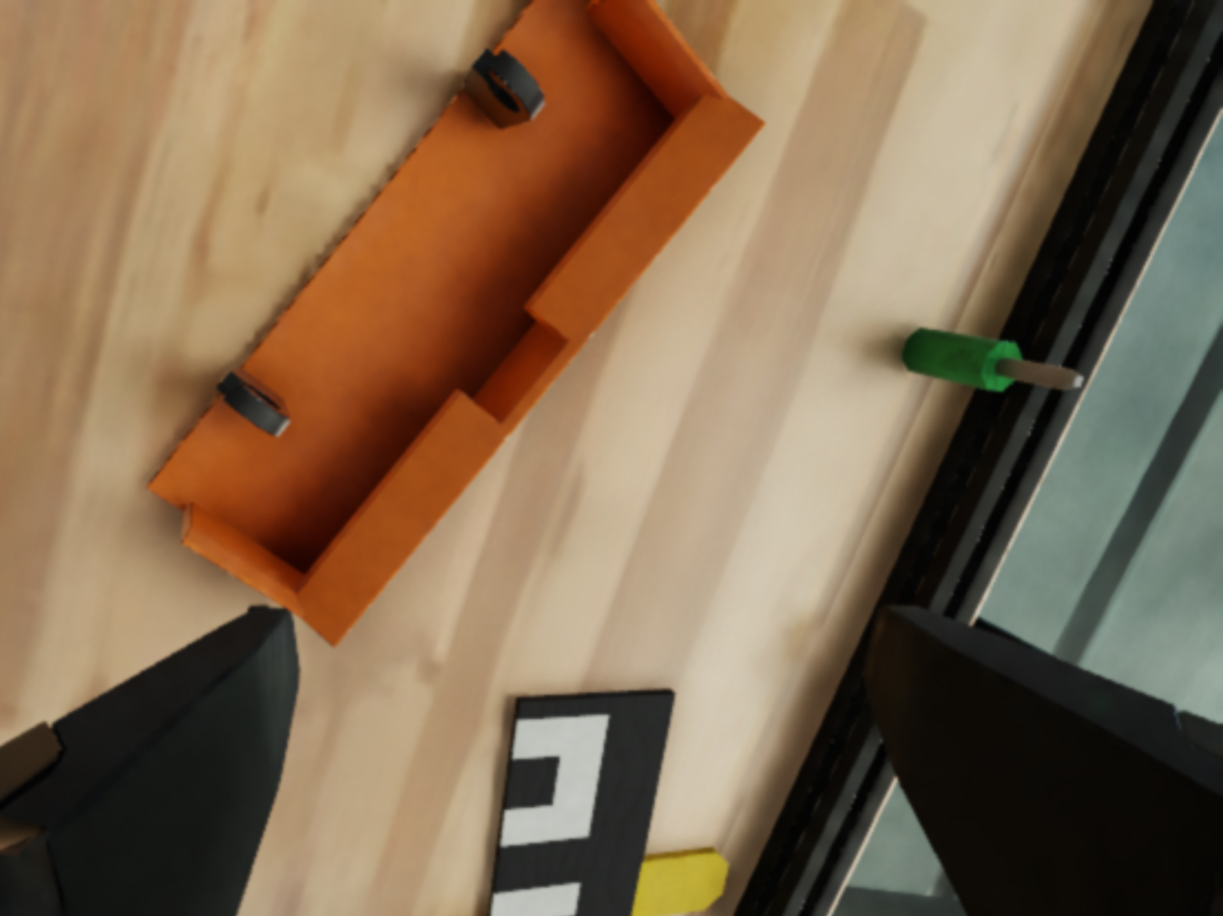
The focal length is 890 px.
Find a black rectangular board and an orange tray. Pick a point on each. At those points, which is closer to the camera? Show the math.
Black rectangular board: at (596, 817), depth ≈ 28.0 cm
Orange tray: at (556, 160), depth ≈ 21.2 cm
Depths: 21.2 < 28.0
Answer: orange tray
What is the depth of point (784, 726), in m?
0.299
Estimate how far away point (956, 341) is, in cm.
24.7
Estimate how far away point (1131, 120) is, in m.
0.254
